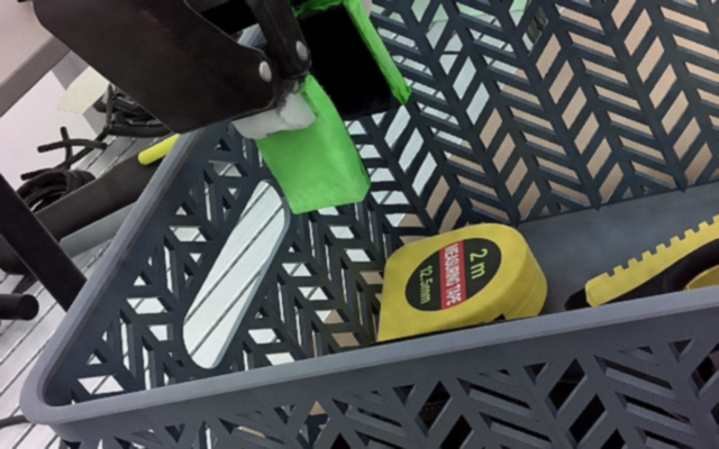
Find the real distance, not the image one, between the blue-grey basket at (613,230) and the spot at pixel (694,173).

~3.9 centimeters

So how far away from us is the blue-grey basket at (613,230) in this picture?

~56.5 centimeters

If I'm looking through this camera, how far away is the spot at pixel (152,158)?

~106.4 centimeters

closer to camera: the spot at pixel (694,173) or the spot at pixel (253,133)?

the spot at pixel (253,133)

Can you estimate how far the spot at pixel (152,158) is from the spot at pixel (109,436)?

~67.7 centimeters

closest to cam between the spot at pixel (109,436) and the spot at pixel (415,301)?

the spot at pixel (109,436)

How far back from the lens is the spot at pixel (702,38)?

~51.6 centimeters

